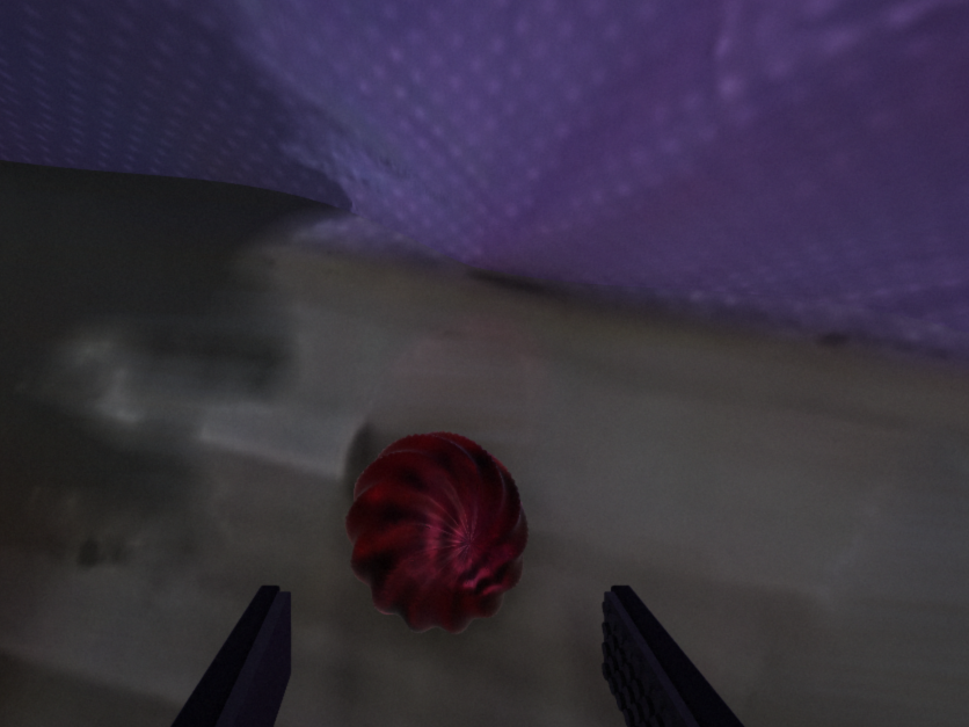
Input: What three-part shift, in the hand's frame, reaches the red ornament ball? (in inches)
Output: left by 0.1 inches, up by 0.9 inches, forward by 0.6 inches
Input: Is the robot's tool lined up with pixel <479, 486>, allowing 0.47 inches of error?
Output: no
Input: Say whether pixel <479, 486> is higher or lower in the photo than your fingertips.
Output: higher
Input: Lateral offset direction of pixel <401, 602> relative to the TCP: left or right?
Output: left
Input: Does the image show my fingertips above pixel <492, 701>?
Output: yes
